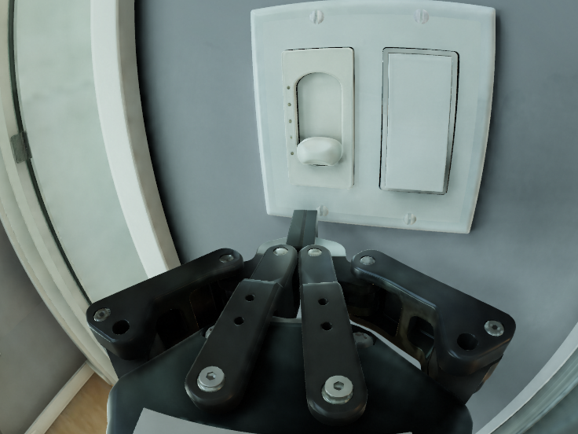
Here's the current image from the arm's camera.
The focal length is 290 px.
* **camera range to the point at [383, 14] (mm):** 93
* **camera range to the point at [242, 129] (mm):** 150
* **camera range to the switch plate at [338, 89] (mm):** 118
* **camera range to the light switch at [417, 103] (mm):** 106
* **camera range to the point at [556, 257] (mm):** 117
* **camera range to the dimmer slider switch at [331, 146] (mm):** 125
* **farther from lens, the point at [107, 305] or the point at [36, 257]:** point at [36, 257]
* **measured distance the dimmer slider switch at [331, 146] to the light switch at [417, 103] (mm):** 43
